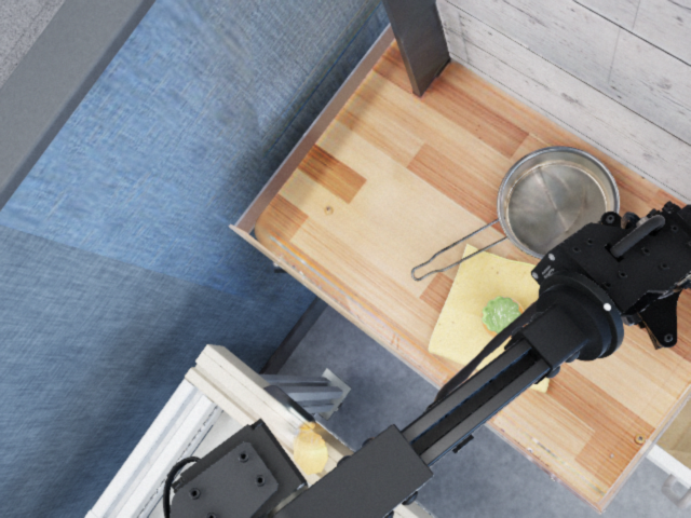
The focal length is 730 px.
**Tell me the distance between the camera and the silver metal pan near column 542, row 212.**
65.2 cm

**how far away is the spot at column 436, row 172 from the camera in this shot**
68.4 cm

**how far between the spot at column 306, row 182 and the silver metal pan near column 542, row 212**
22.7 cm

**which one closer to camera, the spot at column 609, row 144 or the spot at column 306, row 182?**
the spot at column 609, row 144

**Quick one: depth of the spot at column 255, row 404?**
69.6 cm

**Tell me: the spot at column 379, row 474 or the spot at column 618, row 147, which is nearer the camera?**
the spot at column 379, row 474

